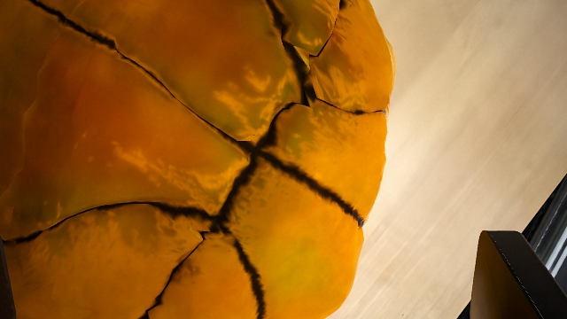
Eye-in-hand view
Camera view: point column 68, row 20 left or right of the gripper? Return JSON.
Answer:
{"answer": "left"}
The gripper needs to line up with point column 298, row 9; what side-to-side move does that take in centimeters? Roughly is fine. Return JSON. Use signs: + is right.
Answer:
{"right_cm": 1}
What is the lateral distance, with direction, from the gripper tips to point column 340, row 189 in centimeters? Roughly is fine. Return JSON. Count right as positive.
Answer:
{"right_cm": 2}
